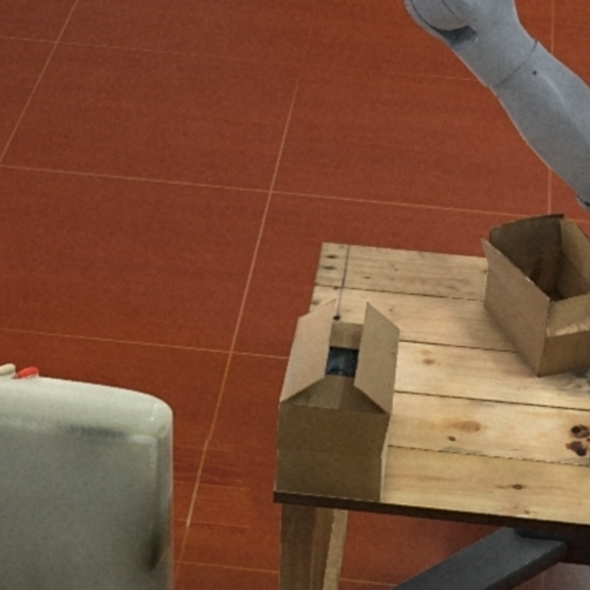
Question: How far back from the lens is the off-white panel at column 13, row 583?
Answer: ~2.56m

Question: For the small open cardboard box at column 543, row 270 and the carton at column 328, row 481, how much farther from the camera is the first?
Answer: ~0.36m

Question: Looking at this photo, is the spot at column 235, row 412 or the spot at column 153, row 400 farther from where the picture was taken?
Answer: The spot at column 235, row 412

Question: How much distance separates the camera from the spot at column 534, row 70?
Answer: ~2.40m

